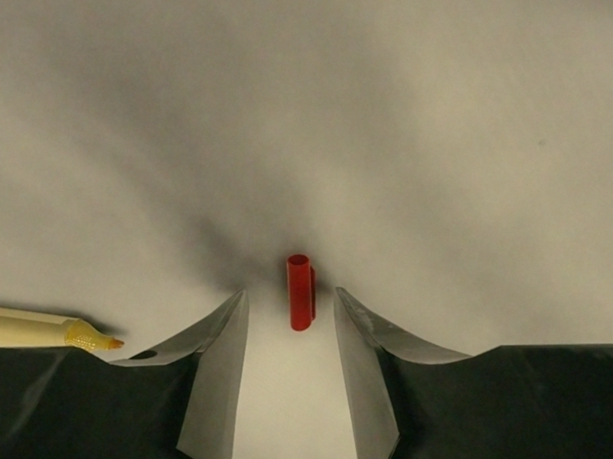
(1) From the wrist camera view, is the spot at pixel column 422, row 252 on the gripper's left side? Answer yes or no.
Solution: no
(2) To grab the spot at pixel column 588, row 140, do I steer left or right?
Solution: right
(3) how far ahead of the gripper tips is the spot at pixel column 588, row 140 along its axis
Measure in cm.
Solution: 2.5
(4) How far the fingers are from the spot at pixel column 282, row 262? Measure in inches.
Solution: 0.5
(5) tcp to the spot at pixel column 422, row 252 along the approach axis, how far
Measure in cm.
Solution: 1.1
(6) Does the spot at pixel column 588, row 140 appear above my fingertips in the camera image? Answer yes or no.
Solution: yes
